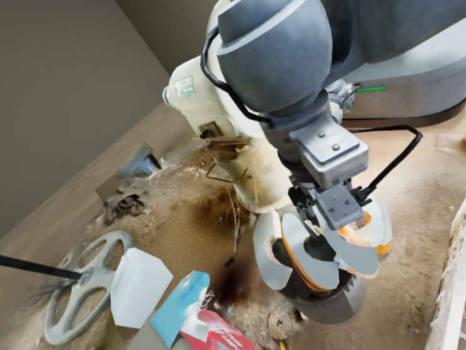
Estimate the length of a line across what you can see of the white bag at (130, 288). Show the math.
Physical span ≈ 17.8 cm
Edges: (114, 280), (157, 302)
Span in pixels = sqrt((157 - 114)^2 + (302 - 280)^2) = 48 px
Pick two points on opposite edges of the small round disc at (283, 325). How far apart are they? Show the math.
Physical span ≈ 7.0 cm
Edges: (268, 325), (294, 325)
Span in pixels = 294 - 268 = 26 px
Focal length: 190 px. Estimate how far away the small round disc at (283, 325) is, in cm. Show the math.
Depth = focal length * physical span / span in pixels = 190 * 7.0 / 26 = 51.2 cm
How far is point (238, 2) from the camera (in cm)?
12.2
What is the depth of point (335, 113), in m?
0.473
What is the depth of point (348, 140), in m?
0.143
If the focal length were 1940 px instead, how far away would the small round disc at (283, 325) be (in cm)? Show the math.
Depth = focal length * physical span / span in pixels = 1940 * 7.0 / 26 = 522.3 cm
